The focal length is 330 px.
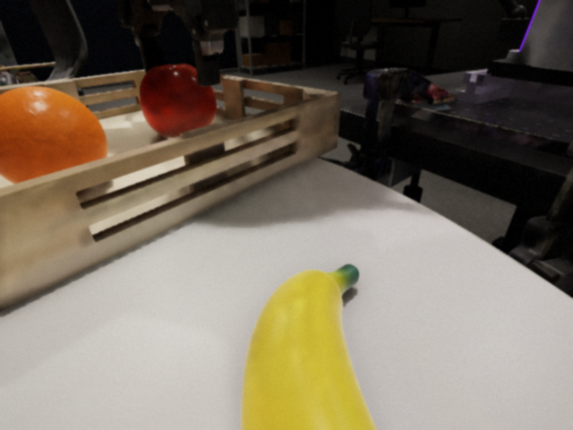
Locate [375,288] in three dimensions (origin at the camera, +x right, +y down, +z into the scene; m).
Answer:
(0.044, 0.037, 0.165)

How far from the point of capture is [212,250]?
19.3cm

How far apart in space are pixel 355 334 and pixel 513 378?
59 mm

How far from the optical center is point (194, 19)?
270 mm

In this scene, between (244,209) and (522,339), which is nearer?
(522,339)

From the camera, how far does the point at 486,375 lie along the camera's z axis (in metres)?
0.126

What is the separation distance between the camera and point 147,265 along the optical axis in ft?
0.597

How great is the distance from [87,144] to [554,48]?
1.447 feet

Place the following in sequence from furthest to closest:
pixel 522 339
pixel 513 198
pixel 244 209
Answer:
pixel 513 198 → pixel 244 209 → pixel 522 339

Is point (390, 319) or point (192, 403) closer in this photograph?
point (192, 403)

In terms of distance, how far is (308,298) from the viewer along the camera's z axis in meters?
0.114

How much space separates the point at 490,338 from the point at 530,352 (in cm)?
1.4

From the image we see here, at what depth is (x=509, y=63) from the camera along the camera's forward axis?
37.7 cm

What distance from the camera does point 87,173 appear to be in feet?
0.531

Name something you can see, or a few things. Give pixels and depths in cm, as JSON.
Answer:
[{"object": "yellow banana", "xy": [303, 350], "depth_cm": 9.2}]

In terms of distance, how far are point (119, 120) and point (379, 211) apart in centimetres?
34.0

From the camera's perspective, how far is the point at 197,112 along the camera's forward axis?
1.055ft

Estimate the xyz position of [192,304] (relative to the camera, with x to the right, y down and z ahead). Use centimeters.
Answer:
(-4.5, 4.2, 15.8)
